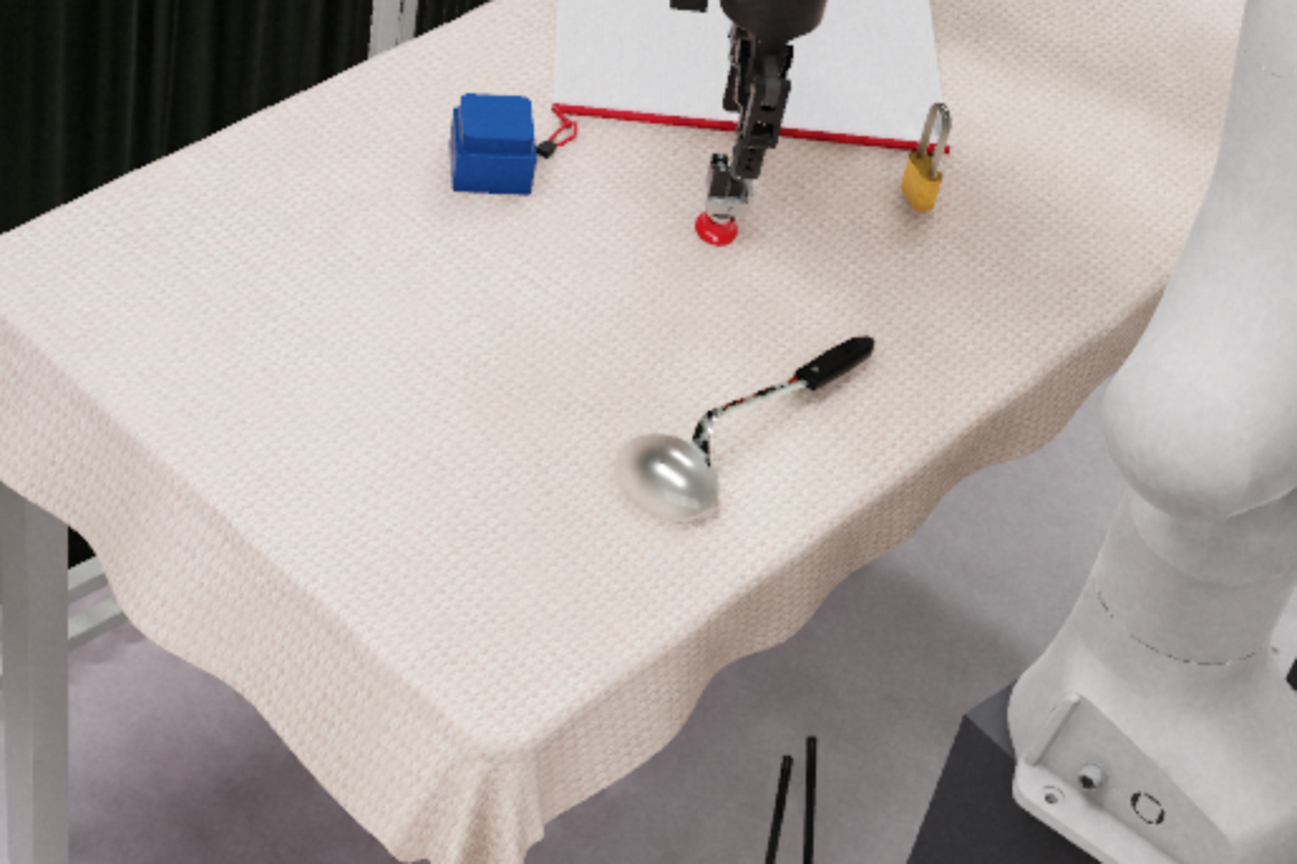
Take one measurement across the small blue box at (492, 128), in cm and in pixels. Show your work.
Real span ≈ 7.7 cm
Opposite edges: (492, 93), (492, 193)
Apparent span = 193 - 93 = 100 px
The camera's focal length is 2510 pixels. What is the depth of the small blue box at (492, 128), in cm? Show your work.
Depth = focal length * real span / apparent span = 2510 * 7.7 / 100 = 193.3 cm
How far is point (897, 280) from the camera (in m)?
1.90
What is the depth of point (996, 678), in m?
2.62
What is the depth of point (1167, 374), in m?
1.29
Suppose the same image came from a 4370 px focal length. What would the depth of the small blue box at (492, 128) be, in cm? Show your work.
Depth = focal length * real span / apparent span = 4370 * 7.7 / 100 = 336.5 cm
